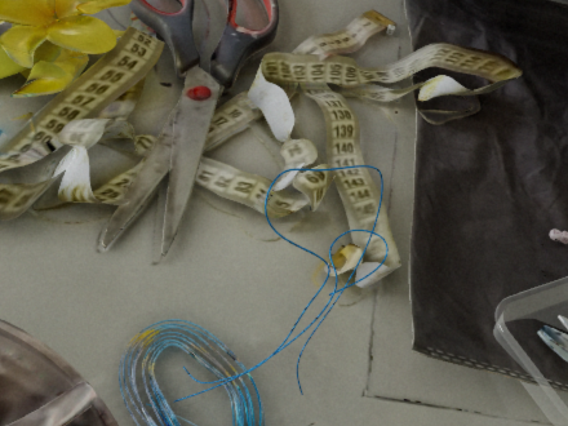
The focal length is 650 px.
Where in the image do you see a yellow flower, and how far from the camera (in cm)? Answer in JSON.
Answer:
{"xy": [53, 25], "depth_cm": 34.4}

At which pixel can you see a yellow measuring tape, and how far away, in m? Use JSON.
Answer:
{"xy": [345, 145], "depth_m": 0.365}

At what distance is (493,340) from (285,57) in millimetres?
203

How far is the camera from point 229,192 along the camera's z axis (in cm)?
32.7

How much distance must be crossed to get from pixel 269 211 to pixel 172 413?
0.117 m

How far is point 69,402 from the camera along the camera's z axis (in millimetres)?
136

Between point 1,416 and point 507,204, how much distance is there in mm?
297

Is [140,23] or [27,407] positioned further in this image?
[140,23]

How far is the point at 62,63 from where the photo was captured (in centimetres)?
35.6

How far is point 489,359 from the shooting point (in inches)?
11.05

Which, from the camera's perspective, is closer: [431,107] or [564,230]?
[564,230]

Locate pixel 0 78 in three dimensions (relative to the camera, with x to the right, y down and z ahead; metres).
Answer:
(-0.150, -0.071, 0.351)

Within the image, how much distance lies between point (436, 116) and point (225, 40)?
134mm

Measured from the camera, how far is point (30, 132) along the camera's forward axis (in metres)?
0.332

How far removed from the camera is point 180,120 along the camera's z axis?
13.88 inches

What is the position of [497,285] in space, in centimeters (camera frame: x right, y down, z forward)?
(10.8, 3.7, 32.4)

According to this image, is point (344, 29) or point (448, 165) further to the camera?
point (344, 29)

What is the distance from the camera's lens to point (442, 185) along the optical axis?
1.163ft

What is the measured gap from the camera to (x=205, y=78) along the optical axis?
1.233 ft
